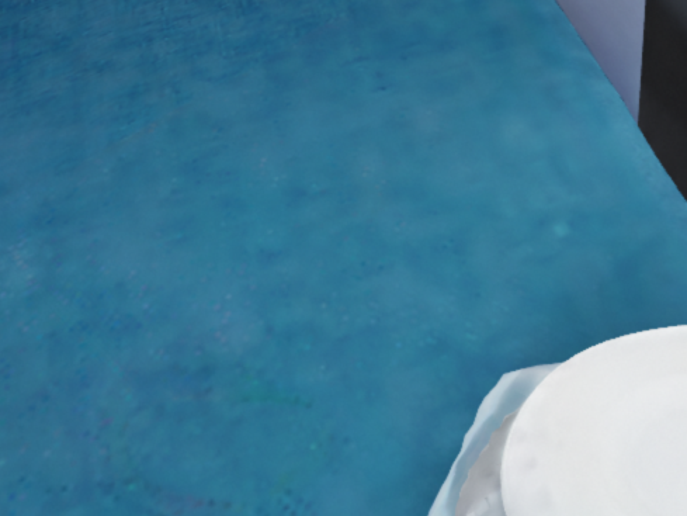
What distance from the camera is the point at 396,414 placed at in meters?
0.25

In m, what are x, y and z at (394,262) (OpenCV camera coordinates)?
(0.012, 0.001, 0.281)

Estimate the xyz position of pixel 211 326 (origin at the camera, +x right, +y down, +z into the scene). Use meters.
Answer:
(-0.030, 0.016, 0.273)

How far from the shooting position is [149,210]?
0.31m

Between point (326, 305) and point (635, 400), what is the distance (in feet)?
0.31

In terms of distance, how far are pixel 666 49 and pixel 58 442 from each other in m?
0.32

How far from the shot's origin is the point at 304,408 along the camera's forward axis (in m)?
0.25

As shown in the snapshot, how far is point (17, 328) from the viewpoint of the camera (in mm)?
281

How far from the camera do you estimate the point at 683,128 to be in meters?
0.48

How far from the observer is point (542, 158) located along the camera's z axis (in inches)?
11.90

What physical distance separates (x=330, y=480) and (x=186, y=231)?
87mm

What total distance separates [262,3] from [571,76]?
4.14 inches

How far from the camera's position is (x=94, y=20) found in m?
0.38

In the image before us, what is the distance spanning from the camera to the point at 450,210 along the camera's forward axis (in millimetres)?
292

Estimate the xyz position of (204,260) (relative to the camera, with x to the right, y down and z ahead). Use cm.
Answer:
(-3.4, 0.1, 29.0)

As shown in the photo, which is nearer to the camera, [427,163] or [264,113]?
[427,163]

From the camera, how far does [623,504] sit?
0.594 feet

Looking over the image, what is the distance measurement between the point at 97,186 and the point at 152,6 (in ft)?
0.29
